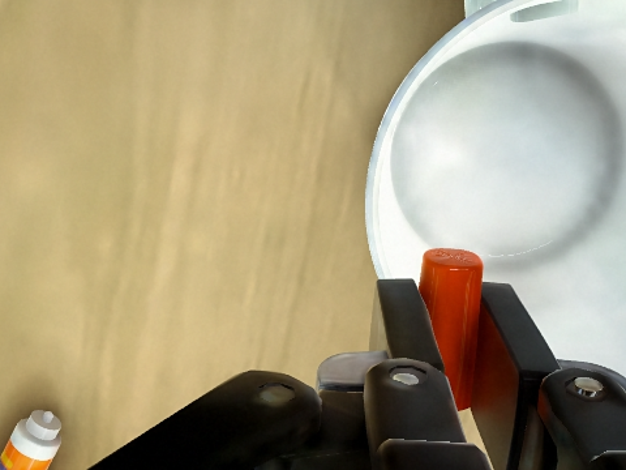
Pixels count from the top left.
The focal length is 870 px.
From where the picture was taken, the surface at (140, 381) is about two hundred ninety-three millimetres away.
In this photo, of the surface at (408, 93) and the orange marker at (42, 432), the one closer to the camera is the surface at (408, 93).
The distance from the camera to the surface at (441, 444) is one hundred millimetres.
